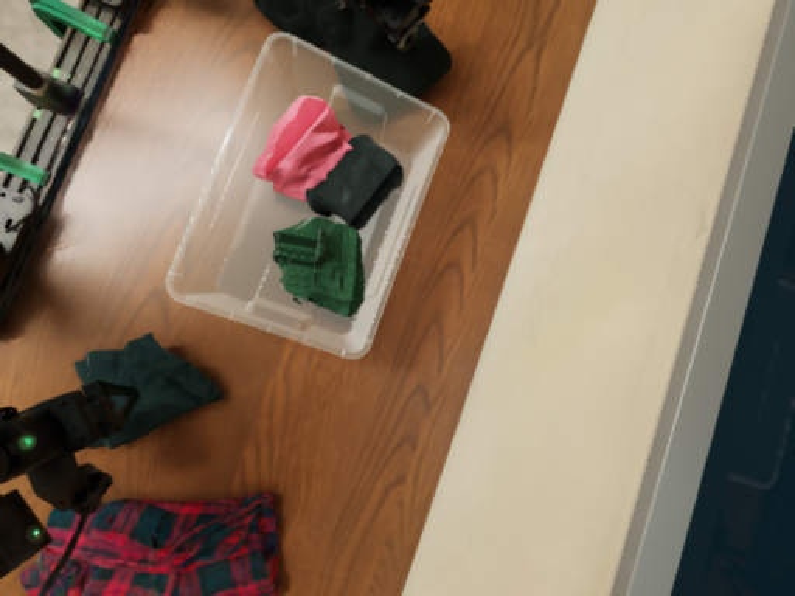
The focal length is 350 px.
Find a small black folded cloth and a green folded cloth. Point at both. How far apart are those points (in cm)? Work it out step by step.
Small black folded cloth: pixel (357, 190), depth: about 54.2 cm
Green folded cloth: pixel (317, 269), depth: about 51.1 cm
Difference across the image: about 13.6 cm
Depth difference = 54.2 - 51.1 = 3.1 cm
Straight-line distance = sqrt(difference across the image^2 + depth difference^2) = sqrt(13.6^2 + 3.1^2) = 13.9 cm
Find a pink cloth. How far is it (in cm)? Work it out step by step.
Location: (298, 134)
Opposite edges: (273, 184), (333, 111)
Span in pixels = sqrt((333 - 273)^2 + (184 - 111)^2) = 94 px
True span: about 14.3 cm
Distance = focal length * true span / span in pixels = 350 * 14.3 / 94 = 53.2 cm
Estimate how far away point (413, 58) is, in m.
0.606
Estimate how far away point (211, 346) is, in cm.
58.0
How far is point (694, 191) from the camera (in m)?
0.370
